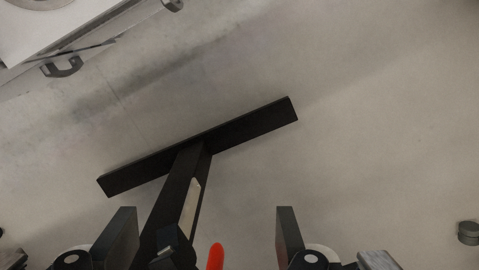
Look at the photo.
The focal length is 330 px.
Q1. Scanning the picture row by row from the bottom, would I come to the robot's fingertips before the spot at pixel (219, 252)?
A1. No.

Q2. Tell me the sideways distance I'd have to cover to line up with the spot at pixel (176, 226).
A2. 0.042 m to the left.

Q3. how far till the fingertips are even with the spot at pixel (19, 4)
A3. About 0.291 m.

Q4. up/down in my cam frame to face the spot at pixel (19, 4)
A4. Up.

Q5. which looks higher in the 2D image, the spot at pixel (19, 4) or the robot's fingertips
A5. The spot at pixel (19, 4).

